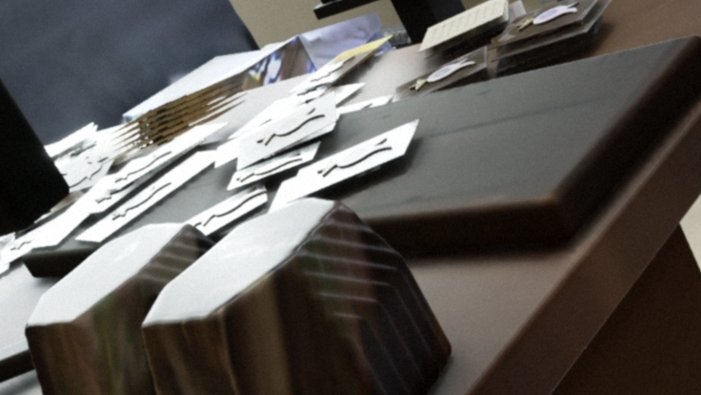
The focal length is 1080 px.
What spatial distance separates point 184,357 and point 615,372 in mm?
163

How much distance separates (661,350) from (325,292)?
0.525ft

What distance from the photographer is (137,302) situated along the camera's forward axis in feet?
1.165

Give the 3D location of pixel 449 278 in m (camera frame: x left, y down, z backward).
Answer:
(-0.036, 0.029, -0.394)

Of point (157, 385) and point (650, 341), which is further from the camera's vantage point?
point (650, 341)

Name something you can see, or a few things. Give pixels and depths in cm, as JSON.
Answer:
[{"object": "white card", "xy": [312, 176], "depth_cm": 49.7}]

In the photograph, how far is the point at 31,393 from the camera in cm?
50.1

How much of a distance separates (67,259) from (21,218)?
0.809ft

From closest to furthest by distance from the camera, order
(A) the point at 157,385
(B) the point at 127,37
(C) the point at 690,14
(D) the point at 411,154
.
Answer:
1. (A) the point at 157,385
2. (D) the point at 411,154
3. (C) the point at 690,14
4. (B) the point at 127,37

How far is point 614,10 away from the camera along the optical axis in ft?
1.932

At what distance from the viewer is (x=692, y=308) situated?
418mm

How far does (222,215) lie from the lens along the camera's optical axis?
0.526m

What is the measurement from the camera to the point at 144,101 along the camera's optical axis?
1592mm

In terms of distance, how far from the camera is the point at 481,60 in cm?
58.5

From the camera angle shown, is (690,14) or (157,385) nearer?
(157,385)

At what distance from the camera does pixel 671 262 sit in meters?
0.412

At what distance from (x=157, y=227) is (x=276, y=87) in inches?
18.36

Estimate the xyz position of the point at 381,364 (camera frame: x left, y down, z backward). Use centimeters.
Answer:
(-0.9, 4.8, -31.1)
